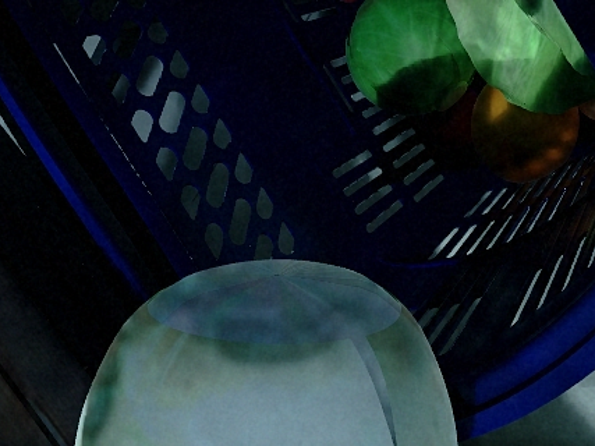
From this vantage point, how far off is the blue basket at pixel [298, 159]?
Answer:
Around 0.534 meters.
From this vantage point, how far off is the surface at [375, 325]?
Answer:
Around 0.117 meters.
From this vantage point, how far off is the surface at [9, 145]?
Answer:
Around 0.544 meters.
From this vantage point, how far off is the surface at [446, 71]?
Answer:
Around 0.545 meters.
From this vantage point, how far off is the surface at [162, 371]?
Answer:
Around 0.109 meters.
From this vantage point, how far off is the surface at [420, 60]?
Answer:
Around 0.538 meters.
